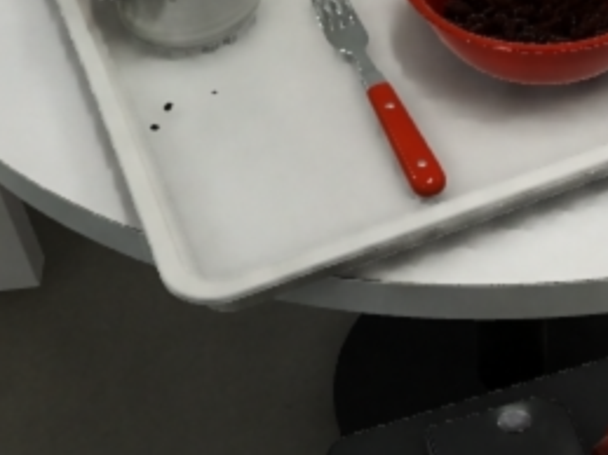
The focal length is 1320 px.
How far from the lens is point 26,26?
2.782ft

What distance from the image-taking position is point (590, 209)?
2.224 feet

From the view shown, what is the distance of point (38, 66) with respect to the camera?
818 mm

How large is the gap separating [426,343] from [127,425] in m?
0.353

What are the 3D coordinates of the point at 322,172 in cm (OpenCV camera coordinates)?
(1.0, -3.0, 71.5)

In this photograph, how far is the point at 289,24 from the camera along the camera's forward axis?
31.70 inches

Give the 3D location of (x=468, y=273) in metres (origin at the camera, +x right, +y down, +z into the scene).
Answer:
(0.082, 0.023, 0.660)

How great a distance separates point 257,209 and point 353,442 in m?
0.238

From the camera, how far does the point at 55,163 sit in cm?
75.6

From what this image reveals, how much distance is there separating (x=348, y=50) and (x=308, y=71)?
0.087 feet

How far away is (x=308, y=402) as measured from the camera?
59.18 inches

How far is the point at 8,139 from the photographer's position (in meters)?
0.776

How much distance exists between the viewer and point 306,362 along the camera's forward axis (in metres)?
1.542

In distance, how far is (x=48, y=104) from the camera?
0.793 meters

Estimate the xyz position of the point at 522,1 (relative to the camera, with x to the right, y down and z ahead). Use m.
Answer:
(0.129, -0.134, 0.776)
